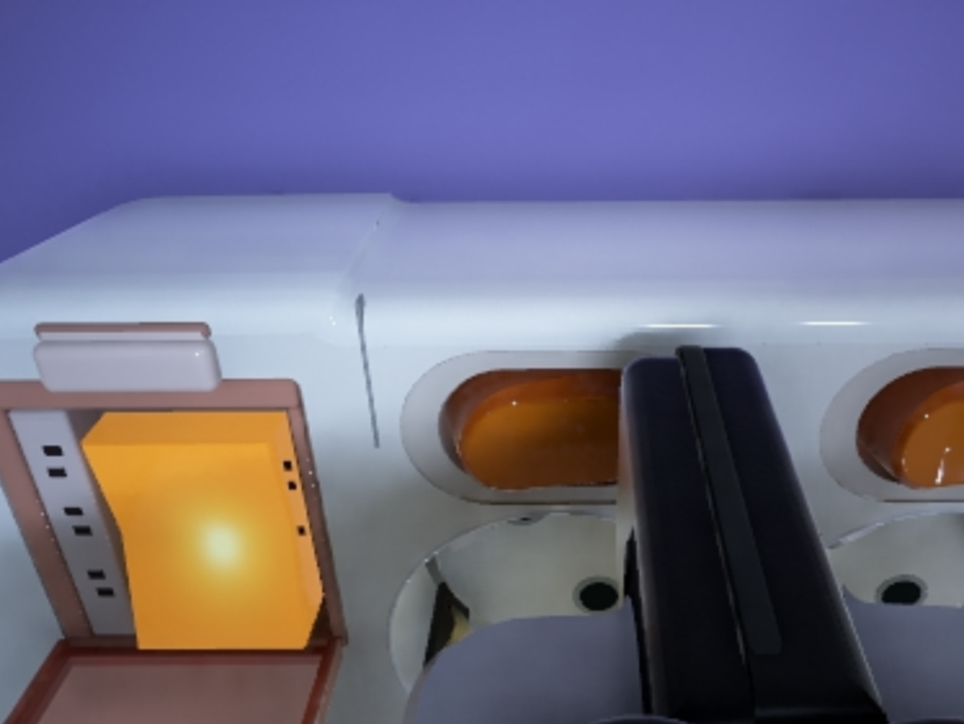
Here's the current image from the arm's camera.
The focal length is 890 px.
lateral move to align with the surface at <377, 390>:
Left by 28 millimetres
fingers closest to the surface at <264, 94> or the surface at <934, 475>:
The surface at <934, 475>
